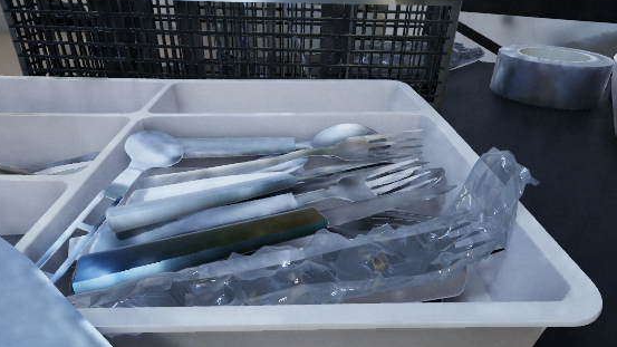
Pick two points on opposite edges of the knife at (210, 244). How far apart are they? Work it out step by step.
Physical size ≈ 18.6 cm
Opposite edges: (73, 275), (447, 192)
Apparent size = sqrt((447 - 73)^2 + (275 - 192)^2) = 383 px
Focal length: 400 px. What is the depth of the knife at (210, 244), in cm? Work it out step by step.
Distance = focal length * physical size / apparent size = 400 * 18.6 / 383 = 19.4 cm
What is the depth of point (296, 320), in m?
0.131
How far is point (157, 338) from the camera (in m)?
0.147
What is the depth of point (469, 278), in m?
0.208
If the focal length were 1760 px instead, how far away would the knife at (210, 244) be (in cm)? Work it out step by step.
Distance = focal length * physical size / apparent size = 1760 * 18.6 / 383 = 85.5 cm
